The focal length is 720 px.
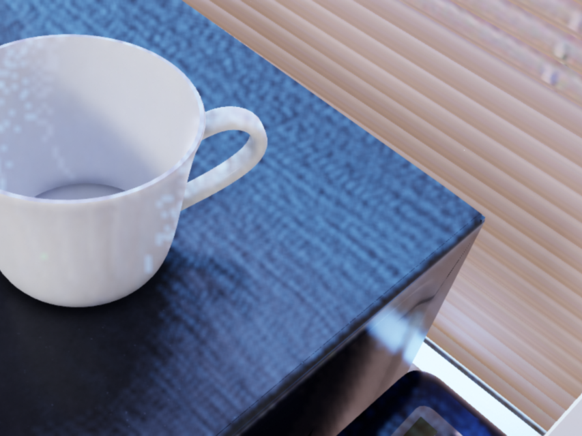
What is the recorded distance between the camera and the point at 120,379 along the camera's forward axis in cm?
30.6

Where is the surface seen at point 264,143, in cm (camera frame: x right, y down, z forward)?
(-1.2, -3.4, 32.9)

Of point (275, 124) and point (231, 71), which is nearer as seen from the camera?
point (275, 124)

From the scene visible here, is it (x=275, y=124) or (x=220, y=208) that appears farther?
(x=275, y=124)

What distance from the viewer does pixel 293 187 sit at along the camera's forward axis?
401mm

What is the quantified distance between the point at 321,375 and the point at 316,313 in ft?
0.118

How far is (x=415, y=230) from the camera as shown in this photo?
39.3 cm

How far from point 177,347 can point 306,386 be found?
0.070 meters

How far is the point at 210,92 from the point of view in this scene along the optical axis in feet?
1.466

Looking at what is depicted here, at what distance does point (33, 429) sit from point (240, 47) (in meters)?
0.289

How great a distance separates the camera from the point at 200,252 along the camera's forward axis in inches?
14.16

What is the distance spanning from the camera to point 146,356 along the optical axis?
12.42 inches

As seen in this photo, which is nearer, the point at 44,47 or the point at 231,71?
the point at 44,47

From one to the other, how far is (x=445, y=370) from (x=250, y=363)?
63.0 centimetres

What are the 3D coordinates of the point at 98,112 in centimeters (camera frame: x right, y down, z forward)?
(-9.2, -5.1, 34.8)

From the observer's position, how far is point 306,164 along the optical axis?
1.363 feet

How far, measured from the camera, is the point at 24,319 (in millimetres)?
319
